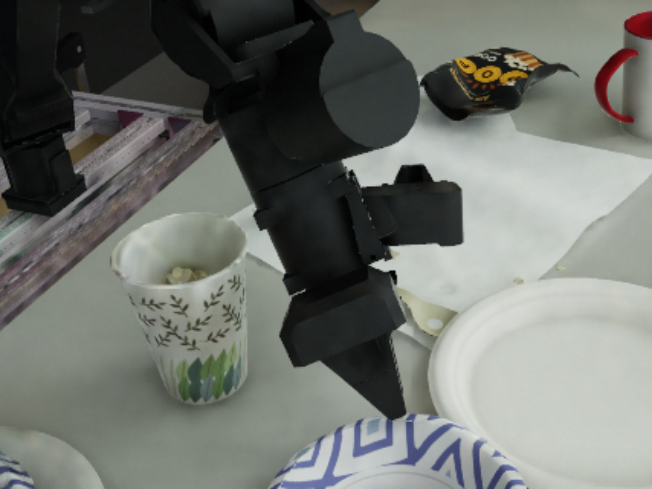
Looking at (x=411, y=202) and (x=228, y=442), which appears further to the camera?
(x=228, y=442)

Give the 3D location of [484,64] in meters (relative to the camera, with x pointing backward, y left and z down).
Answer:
(-0.969, -0.176, -0.199)

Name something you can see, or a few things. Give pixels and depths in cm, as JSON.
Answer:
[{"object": "patterned paper cup", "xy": [180, 315], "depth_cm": 55.8}, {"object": "black packet", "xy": [503, 81], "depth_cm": 93.8}]

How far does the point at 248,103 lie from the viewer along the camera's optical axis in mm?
480

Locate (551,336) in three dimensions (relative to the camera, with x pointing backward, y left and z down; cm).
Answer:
(-64.6, -16.7, 6.8)

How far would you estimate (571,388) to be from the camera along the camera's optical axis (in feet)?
1.965

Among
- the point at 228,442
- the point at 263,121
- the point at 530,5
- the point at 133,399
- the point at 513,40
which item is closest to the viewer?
the point at 263,121

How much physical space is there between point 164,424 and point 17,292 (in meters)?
0.280

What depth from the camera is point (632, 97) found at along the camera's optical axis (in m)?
0.878

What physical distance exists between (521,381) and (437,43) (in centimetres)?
66.2

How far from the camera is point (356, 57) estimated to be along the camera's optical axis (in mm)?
417

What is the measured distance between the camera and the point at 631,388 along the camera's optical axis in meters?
0.594

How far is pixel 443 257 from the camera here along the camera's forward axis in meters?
0.740

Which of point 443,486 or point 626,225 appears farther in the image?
point 626,225

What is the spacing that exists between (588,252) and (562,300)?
8.8 centimetres

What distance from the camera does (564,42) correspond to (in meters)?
1.131

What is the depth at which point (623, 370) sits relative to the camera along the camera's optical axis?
0.610 meters

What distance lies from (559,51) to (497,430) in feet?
2.210
